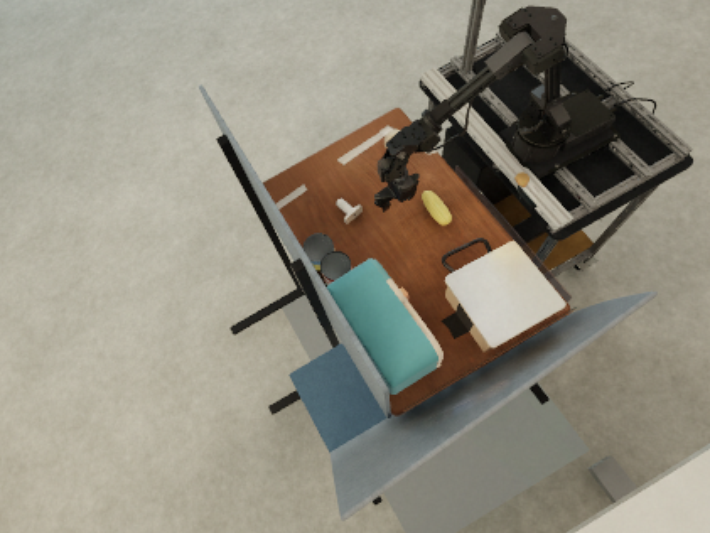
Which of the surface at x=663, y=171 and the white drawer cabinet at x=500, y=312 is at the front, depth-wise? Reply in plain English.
That would be the white drawer cabinet at x=500, y=312.
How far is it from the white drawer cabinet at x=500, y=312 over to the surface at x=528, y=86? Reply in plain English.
Straight line: 0.62 m.
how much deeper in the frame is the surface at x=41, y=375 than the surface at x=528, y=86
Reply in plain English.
It's 0.47 m deeper.
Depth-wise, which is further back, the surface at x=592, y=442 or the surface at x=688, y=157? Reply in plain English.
The surface at x=592, y=442 is the farther one.
